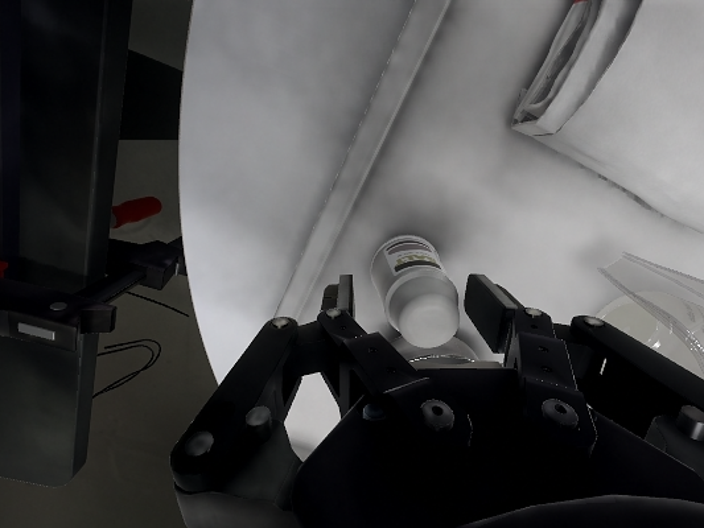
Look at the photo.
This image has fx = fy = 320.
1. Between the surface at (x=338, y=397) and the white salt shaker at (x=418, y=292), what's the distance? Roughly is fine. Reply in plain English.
That's roughly 0.06 metres.
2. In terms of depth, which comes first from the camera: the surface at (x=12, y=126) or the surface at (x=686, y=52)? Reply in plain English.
The surface at (x=686, y=52) is closest.
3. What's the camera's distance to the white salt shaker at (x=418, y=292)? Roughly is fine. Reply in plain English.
Estimated at 0.14 metres.
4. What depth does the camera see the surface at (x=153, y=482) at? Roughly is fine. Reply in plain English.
I'd say 1.34 metres.
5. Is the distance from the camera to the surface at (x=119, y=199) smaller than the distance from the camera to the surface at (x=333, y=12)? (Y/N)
N
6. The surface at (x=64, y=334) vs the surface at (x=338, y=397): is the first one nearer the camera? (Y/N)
N
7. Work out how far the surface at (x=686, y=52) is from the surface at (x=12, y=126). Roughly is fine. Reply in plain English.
That's roughly 0.33 metres.
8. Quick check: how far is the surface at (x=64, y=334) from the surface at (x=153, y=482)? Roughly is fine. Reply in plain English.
1.62 metres or so.
